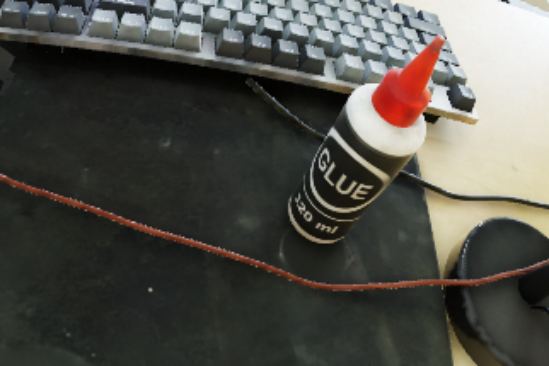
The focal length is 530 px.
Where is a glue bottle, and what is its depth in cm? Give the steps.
Position in the image: (333, 208)
Opposite edges: (320, 146), (384, 190)
Apparent size = √((384 − 320)² + (190 − 146)²) = 78 px
Actual size ≈ 4.0 cm
Distance from the camera = focal length × actual size ÷ apparent size = 530 × 4.0 ÷ 78 = 27.2 cm
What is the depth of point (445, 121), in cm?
39.6
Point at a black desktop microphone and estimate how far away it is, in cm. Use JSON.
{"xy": [498, 244], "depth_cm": 32.0}
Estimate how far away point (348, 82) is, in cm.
35.0
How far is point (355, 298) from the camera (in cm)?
30.2
